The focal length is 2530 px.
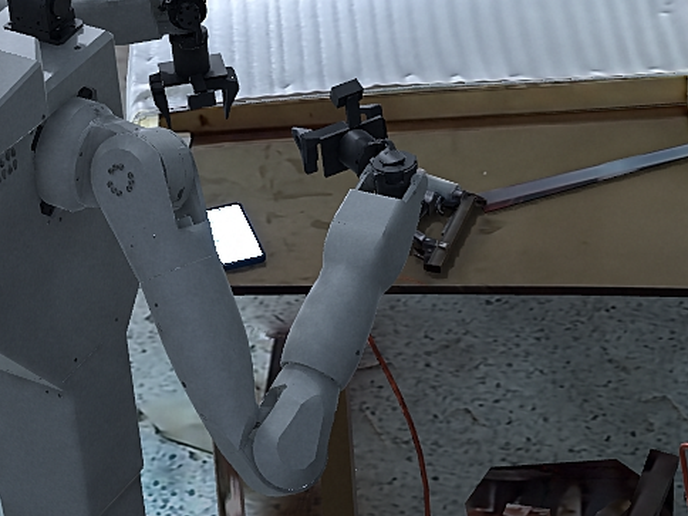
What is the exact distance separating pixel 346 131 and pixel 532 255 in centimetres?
63.2

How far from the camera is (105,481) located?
383.8 centimetres

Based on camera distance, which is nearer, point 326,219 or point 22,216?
point 22,216

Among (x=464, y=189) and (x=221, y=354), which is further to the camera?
(x=464, y=189)

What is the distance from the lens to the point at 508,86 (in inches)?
177.40

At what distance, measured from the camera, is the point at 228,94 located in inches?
156.93

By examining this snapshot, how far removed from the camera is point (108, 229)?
365.2cm

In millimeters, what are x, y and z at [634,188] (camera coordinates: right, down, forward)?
(499, -120, 4334)

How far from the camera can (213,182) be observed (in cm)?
441.1

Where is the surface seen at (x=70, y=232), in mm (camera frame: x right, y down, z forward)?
(-385, -36, 3563)

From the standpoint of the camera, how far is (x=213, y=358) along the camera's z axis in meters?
3.395

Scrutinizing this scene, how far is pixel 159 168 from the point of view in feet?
11.110

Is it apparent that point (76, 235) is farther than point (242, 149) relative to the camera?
No

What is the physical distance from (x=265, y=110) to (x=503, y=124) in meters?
0.427

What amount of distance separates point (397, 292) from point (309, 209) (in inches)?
10.67

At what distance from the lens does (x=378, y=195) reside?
11.662 ft

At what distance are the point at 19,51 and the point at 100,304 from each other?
494 mm
